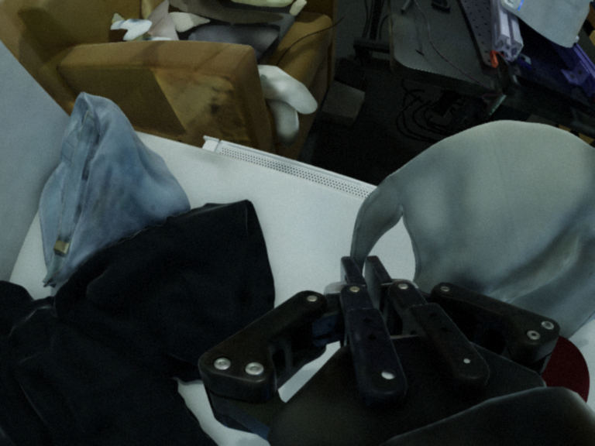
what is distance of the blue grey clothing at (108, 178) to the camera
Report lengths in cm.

It's 19.7 centimeters away.

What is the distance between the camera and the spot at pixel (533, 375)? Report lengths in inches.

I'd say 2.5 inches.

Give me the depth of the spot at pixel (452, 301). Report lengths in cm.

It's roughly 10.8 centimeters from the lens.

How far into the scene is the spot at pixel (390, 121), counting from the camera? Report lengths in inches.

It's 48.2 inches away.

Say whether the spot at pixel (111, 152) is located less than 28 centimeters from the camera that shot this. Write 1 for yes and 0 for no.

1

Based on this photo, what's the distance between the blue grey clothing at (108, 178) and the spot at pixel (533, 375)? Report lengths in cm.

About 26.5 centimeters, straight-line.

